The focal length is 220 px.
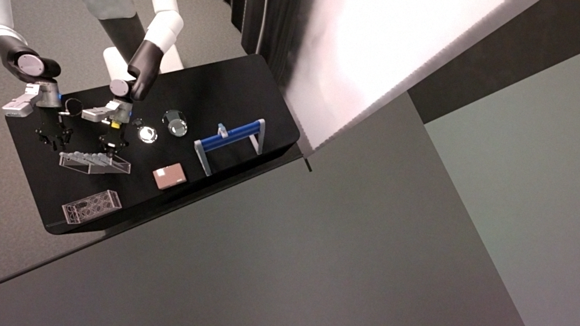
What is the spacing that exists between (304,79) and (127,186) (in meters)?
1.265

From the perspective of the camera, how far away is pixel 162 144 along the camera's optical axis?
1.087 metres

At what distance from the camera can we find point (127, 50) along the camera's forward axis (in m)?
1.182

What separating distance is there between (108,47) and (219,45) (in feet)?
2.910

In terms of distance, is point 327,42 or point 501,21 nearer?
point 501,21

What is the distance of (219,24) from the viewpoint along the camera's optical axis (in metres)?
2.168

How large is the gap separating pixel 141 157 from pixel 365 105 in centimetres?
115.3

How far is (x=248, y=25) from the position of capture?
6.105 feet

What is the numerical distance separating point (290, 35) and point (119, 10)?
33.86 inches

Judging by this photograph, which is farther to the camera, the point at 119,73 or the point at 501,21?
the point at 119,73

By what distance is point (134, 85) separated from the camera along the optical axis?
2.554 ft

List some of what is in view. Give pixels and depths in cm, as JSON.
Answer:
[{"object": "pink pipette tip box", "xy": [163, 178], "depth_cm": 100.4}, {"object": "clear glass beaker", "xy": [177, 124], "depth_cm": 110.6}, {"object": "erlenmeyer flask", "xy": [150, 135], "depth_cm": 102.2}]

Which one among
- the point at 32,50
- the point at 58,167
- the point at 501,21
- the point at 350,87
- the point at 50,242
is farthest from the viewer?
the point at 50,242

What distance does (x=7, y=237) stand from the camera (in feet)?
4.556

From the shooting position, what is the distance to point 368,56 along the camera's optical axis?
107.2 centimetres

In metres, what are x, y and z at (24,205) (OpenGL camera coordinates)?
(-1.725, -0.275, -1.447)

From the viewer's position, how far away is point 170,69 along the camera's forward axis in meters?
1.656

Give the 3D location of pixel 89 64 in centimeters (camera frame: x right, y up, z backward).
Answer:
(-157.5, 77.9, -175.1)
